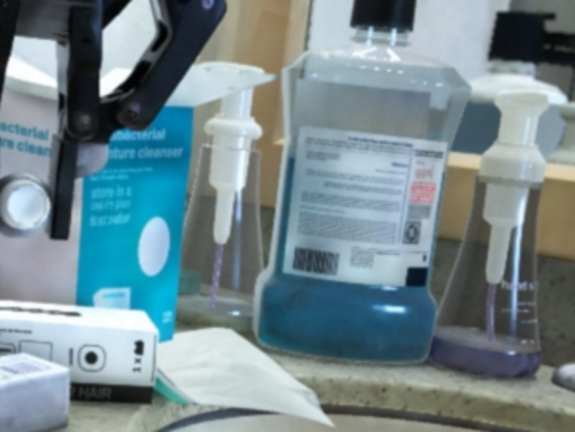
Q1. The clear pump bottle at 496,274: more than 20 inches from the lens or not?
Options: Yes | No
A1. Yes

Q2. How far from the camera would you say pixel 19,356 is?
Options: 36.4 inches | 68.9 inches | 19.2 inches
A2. 19.2 inches

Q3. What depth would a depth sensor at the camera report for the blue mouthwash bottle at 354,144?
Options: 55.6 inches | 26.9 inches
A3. 26.9 inches

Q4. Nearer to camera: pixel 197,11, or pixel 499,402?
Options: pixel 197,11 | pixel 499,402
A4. pixel 197,11

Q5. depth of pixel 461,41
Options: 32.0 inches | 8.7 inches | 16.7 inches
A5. 32.0 inches

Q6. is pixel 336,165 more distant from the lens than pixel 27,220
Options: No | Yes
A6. Yes

